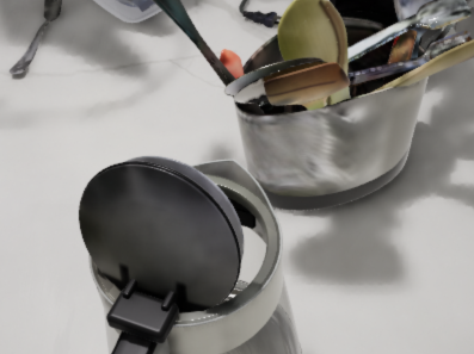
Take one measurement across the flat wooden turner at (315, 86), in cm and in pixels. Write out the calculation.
True size ≈ 6.5 cm
Edge pixels: (268, 100), (348, 78)
Apparent size = √((348 − 268)² + (100 − 78)²) = 83 px
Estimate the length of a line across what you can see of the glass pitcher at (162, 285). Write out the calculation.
True size ≈ 12.2 cm
Edge pixels: (96, 288), (285, 281)
Apparent size = √((285 − 96)² + (288 − 281)²) = 189 px
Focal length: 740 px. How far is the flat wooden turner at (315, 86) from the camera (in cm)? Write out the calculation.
Distance from the camera = focal length × true size ÷ apparent size = 740 × 6.5 ÷ 83 = 58.0 cm
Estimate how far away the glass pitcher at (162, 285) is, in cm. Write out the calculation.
Distance from the camera = focal length × true size ÷ apparent size = 740 × 12.2 ÷ 189 = 47.8 cm
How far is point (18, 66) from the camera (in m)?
0.950
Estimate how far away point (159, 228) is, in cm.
42.0
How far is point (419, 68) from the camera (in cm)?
66.3
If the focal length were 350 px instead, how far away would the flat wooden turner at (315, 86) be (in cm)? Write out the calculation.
Distance from the camera = focal length × true size ÷ apparent size = 350 × 6.5 ÷ 83 = 27.4 cm
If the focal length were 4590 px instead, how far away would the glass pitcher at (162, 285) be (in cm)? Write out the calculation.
Distance from the camera = focal length × true size ÷ apparent size = 4590 × 12.2 ÷ 189 = 296.3 cm
